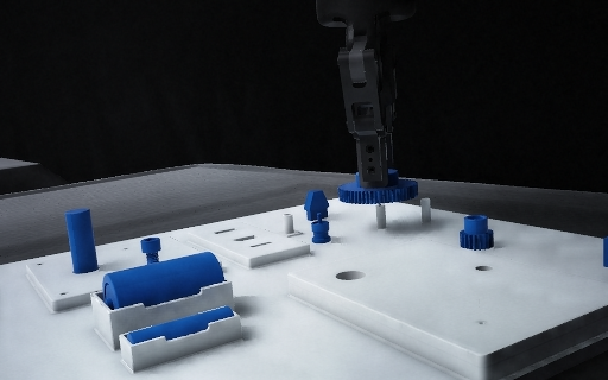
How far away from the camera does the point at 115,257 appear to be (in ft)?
1.503

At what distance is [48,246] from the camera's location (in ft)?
1.905

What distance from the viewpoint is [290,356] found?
0.925ft

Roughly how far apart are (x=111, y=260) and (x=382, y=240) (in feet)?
0.656

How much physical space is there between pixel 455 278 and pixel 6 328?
24.9cm

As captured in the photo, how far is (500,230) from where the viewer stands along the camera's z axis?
0.470 m

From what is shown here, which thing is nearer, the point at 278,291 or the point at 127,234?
the point at 278,291

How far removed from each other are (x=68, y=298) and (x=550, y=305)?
26.7 cm

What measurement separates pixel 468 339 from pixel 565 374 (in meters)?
0.044

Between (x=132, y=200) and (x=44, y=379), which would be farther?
(x=132, y=200)

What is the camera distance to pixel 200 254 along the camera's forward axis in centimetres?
34.3

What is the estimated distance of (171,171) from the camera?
1.081m

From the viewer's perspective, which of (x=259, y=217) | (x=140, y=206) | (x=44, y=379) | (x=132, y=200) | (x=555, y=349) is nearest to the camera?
(x=555, y=349)

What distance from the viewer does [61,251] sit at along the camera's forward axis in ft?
1.830

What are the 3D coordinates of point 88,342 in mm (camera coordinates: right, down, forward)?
(-110, 78, 319)

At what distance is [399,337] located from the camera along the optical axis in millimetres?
279

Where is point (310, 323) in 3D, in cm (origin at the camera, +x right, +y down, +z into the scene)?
(0.3, 6.8, 31.9)
